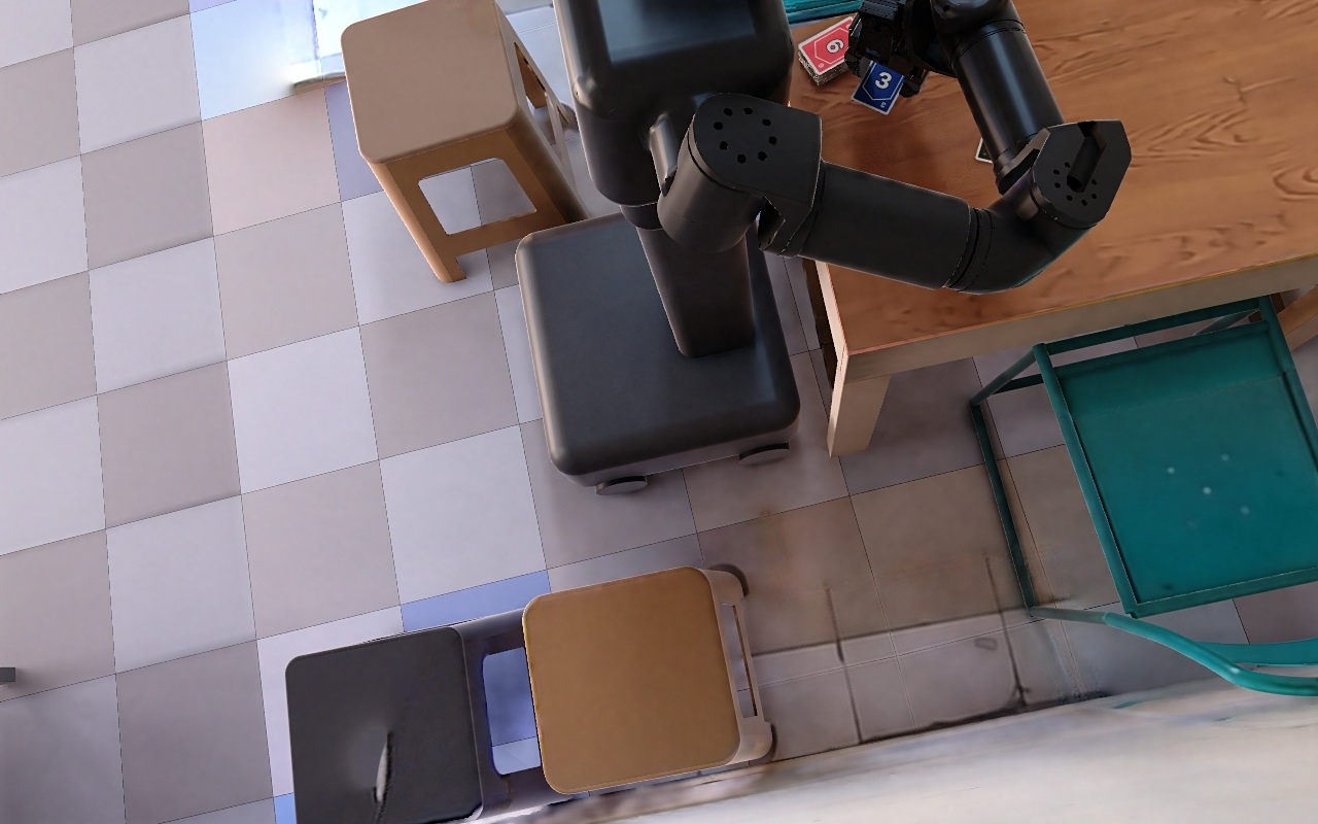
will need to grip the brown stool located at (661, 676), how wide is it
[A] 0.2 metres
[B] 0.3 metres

[B]

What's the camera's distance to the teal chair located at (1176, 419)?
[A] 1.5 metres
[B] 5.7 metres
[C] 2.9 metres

[A]

